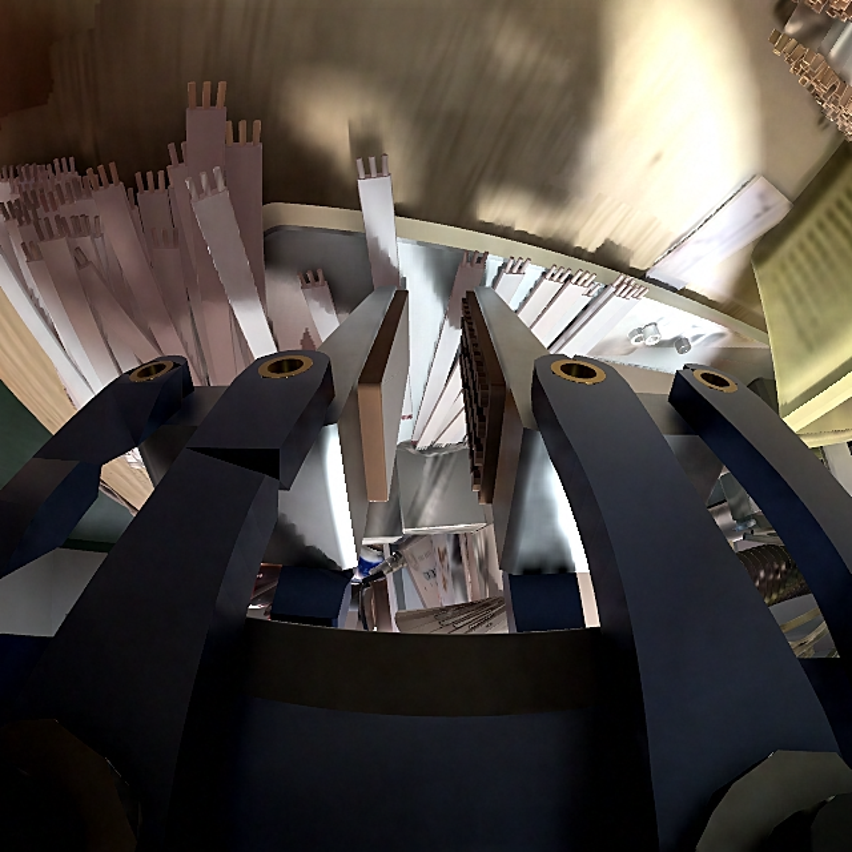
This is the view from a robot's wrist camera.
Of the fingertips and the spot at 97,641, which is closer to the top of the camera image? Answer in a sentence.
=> The fingertips are closer to the top edge than the spot at 97,641.
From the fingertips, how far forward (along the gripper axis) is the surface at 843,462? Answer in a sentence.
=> The surface at 843,462 is 11 millimetres ahead.
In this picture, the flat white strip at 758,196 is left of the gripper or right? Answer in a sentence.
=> I'm going with right.
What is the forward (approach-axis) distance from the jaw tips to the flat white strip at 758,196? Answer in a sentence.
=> That'd be 16 millimetres.
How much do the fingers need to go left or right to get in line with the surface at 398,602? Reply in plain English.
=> 37 millimetres to the left to line up with the surface at 398,602.
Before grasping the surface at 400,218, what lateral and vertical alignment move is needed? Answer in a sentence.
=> Move 8 millimetres to the left and 27 millimetres up to align with the surface at 400,218.
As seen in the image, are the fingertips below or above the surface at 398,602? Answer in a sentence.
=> The fingertips appear above the surface at 398,602 in the image.
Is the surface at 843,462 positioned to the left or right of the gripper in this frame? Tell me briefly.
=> Confirmed: right.
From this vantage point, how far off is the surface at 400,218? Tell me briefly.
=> Somewhere near 90 millimetres.
